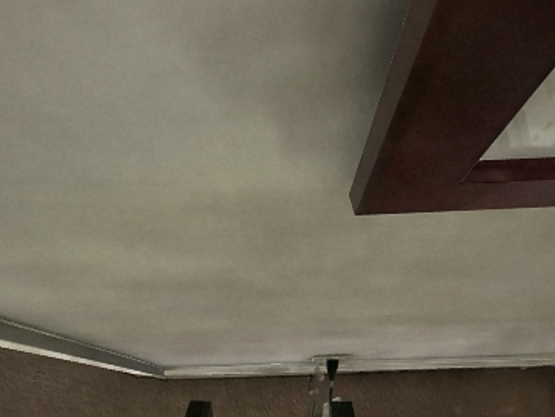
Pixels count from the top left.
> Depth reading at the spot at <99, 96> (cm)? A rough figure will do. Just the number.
18
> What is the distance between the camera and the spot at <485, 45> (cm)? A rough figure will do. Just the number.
13
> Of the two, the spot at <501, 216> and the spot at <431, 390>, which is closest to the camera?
spot at <501, 216>
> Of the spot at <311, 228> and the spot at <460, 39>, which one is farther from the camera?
spot at <311, 228>
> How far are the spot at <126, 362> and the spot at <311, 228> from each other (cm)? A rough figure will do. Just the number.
87
